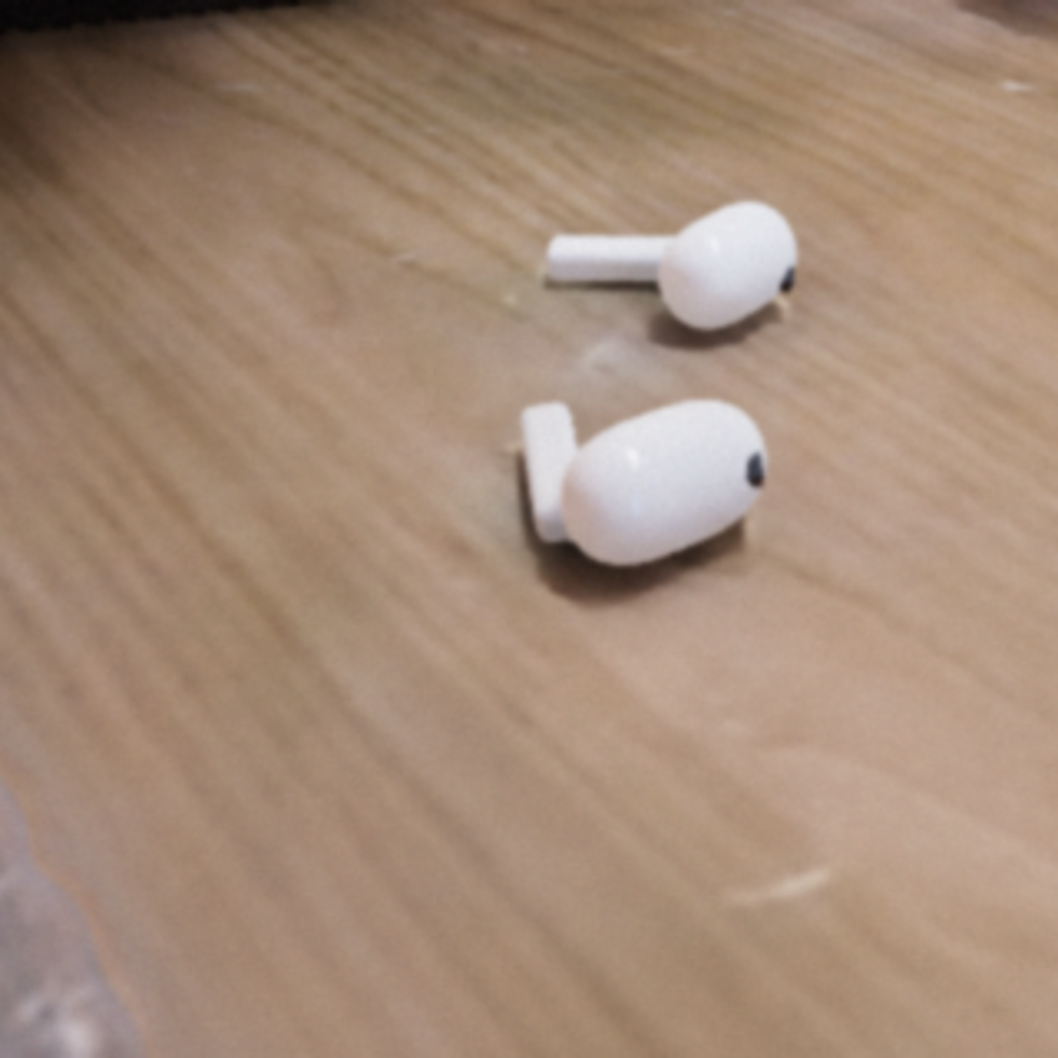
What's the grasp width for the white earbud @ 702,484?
1.6 centimetres
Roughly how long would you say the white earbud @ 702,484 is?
2.8 centimetres
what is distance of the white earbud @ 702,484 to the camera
19.8 centimetres
